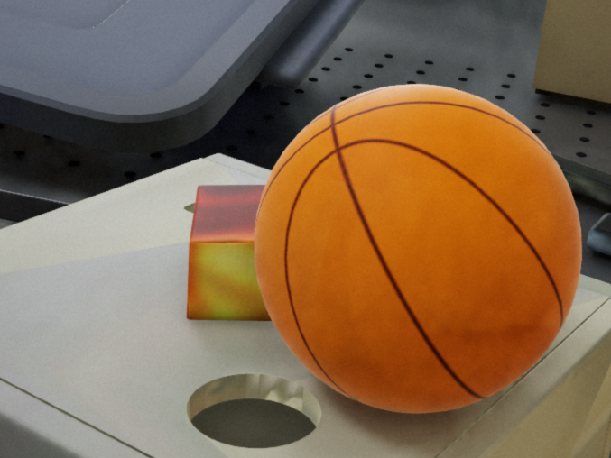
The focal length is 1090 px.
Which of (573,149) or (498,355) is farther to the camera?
(573,149)

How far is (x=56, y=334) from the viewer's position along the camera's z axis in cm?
23.1

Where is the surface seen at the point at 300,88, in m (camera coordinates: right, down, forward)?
(-0.003, -0.074, 0.580)

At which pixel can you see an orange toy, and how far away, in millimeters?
[473, 240], 179 millimeters

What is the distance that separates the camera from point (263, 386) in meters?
0.22

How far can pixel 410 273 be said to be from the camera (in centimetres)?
17.9

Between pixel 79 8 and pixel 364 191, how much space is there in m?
0.35

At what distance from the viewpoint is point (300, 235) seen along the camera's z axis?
0.19 m

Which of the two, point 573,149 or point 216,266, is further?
point 573,149

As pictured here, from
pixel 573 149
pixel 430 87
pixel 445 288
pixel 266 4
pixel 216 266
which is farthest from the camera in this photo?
pixel 573 149

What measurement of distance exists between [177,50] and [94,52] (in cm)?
3.4

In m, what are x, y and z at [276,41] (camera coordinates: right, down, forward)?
(-0.012, -0.078, 0.454)

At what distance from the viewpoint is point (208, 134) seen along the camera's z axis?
501mm

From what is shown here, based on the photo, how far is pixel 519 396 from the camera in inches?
8.68

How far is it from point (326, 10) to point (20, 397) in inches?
12.44

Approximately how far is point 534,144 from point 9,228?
0.469ft

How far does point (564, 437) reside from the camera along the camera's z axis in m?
0.24

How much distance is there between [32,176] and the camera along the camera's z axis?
1.437 feet
